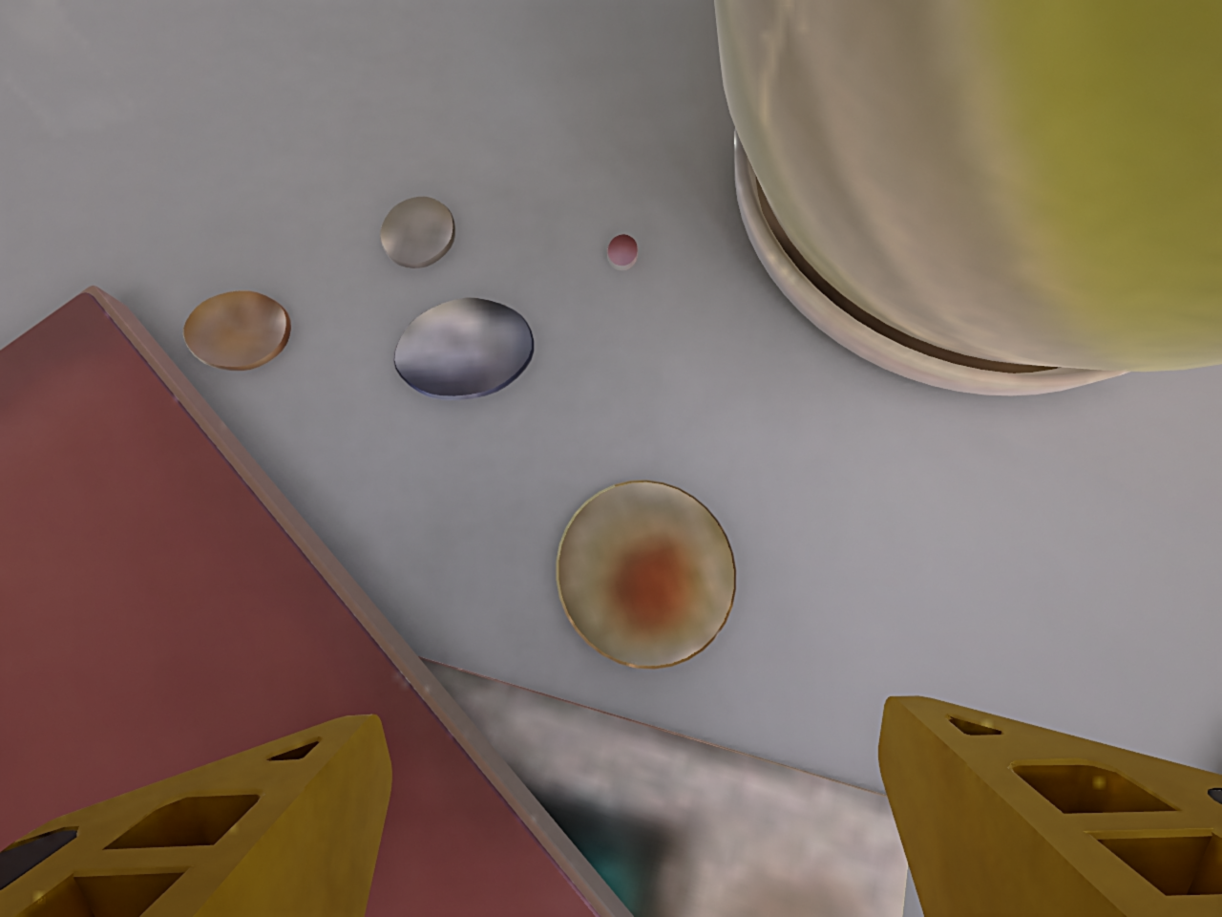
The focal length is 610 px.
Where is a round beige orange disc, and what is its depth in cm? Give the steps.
Pixel: (617, 574)
Endpoints: (646, 479), (646, 668)
Size in pixels = 668 - 479 = 189 px
Physical size ≈ 4.7 cm
Distance = focal length · physical size / size in pixels = 610 · 4.7 / 189 = 15.2 cm
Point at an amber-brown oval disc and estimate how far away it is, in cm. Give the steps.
Pixel: (249, 315)
Endpoints: (183, 330), (291, 330)
Size in pixels = 291 - 183 = 108 px
Physical size ≈ 3.0 cm
Distance = focal length · physical size / size in pixels = 610 · 3.0 / 108 = 16.9 cm
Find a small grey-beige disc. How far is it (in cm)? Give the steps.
Pixel: (418, 221)
Endpoints: (390, 259), (444, 205)
Size in pixels = √((444 - 390)² + (259 - 205)²) = 76 px
Physical size ≈ 2.3 cm
Distance = focal length · physical size / size in pixels = 610 · 2.3 / 76 = 18.5 cm
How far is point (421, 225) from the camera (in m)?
0.182
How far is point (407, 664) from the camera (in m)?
0.137
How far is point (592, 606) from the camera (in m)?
0.151
